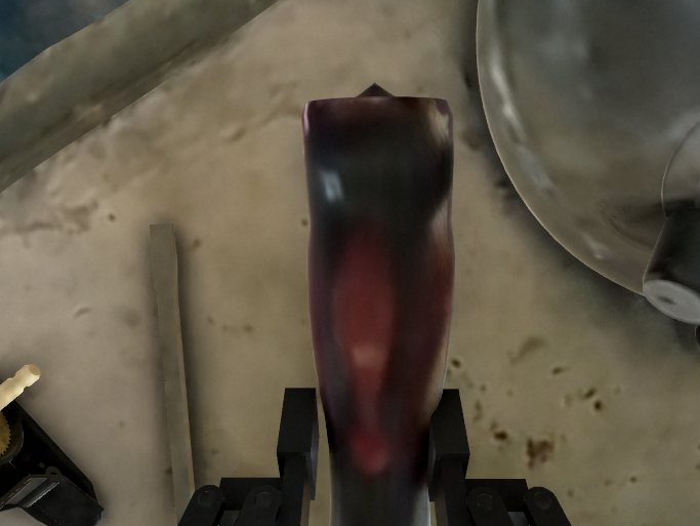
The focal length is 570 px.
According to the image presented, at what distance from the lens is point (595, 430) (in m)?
0.209

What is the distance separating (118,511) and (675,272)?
0.203 m

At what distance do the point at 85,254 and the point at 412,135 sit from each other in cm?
14.4

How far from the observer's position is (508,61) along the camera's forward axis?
159 mm

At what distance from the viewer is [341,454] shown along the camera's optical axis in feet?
0.401

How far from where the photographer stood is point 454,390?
0.412ft

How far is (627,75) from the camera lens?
11.4cm

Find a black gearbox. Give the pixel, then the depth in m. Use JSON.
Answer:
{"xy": [46, 474], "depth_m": 0.197}

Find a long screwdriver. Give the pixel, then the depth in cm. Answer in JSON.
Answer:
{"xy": [387, 406], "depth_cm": 11.3}

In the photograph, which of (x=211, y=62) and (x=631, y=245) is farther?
(x=211, y=62)

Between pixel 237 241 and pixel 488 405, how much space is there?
109mm

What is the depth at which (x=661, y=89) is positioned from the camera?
0.109m

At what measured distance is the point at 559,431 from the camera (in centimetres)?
20.9

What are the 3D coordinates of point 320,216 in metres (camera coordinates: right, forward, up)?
(-0.006, 0.111, 0.009)

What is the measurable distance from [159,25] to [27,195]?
83mm

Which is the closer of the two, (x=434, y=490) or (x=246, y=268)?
(x=434, y=490)

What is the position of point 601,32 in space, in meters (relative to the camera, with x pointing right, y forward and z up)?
(0.052, 0.118, 0.048)

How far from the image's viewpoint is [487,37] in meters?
0.168
